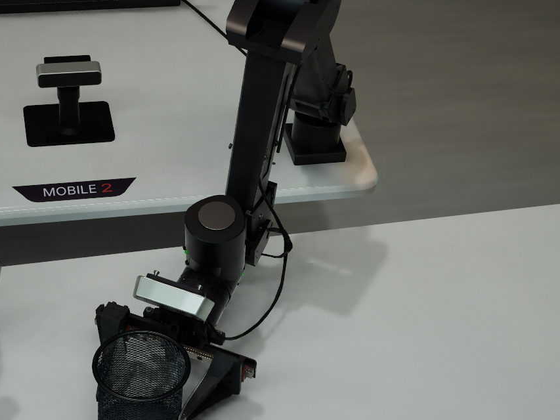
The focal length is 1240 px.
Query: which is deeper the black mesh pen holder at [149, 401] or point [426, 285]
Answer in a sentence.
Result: Point [426, 285] is the more distant one.
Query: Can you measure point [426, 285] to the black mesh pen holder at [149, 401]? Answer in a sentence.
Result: It's about 1.4 feet.
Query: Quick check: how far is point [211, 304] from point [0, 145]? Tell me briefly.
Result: About 1.6 feet.
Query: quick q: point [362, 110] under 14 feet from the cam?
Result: yes
